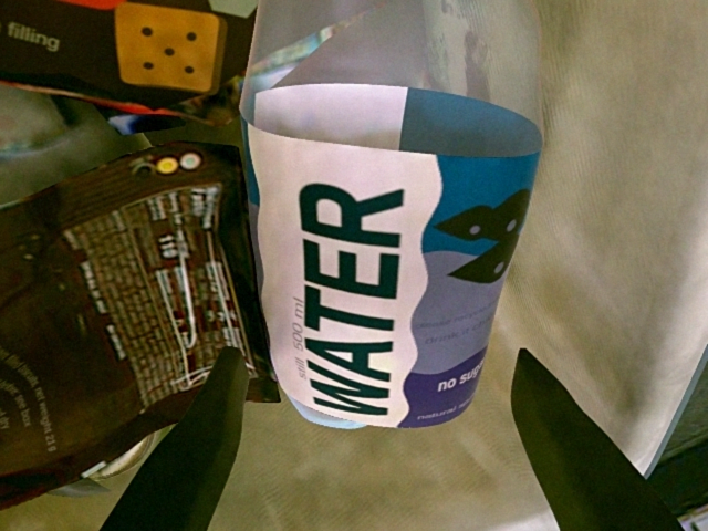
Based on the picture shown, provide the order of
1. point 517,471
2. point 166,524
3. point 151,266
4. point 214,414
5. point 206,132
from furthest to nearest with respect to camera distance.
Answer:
point 206,132 → point 517,471 → point 151,266 → point 214,414 → point 166,524

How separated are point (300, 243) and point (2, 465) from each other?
0.107 metres

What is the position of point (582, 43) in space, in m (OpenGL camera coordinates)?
(0.047, 0.046, -0.101)

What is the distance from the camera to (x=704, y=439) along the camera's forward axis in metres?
1.017

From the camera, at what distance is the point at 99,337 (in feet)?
0.466

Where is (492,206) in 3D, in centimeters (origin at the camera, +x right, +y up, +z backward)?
(2.9, 1.2, -10.4)

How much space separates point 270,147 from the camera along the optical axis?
10.6 centimetres

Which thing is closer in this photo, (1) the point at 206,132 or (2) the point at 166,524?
(2) the point at 166,524

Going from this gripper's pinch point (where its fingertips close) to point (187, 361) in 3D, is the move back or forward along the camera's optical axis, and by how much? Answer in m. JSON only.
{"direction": "forward", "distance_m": 0.019}

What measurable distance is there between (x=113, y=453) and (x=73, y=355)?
37mm

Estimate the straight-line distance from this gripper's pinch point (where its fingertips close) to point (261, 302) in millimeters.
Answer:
35

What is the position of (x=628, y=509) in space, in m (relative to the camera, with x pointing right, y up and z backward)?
(0.055, -0.049, -0.099)

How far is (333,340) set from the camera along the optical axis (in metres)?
0.128

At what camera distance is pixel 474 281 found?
11.6cm

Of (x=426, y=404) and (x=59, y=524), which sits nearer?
(x=426, y=404)

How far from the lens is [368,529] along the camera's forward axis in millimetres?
170

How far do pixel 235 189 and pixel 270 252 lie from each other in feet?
0.071

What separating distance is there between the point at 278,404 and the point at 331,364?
9.2 centimetres

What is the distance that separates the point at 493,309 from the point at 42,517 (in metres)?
0.171

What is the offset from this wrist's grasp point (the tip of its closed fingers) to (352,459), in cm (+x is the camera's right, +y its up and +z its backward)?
(-0.7, -5.1, -4.8)

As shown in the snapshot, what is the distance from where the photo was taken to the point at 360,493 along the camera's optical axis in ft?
0.588

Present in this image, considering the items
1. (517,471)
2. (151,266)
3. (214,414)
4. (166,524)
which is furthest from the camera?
(517,471)

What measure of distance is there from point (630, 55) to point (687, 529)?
119.9 centimetres

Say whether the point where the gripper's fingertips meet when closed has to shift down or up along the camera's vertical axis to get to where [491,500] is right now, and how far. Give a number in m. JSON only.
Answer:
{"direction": "down", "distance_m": 0.057}

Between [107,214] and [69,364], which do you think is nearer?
[107,214]

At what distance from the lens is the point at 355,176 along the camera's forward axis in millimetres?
100

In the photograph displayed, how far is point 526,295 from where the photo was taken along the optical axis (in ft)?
0.551
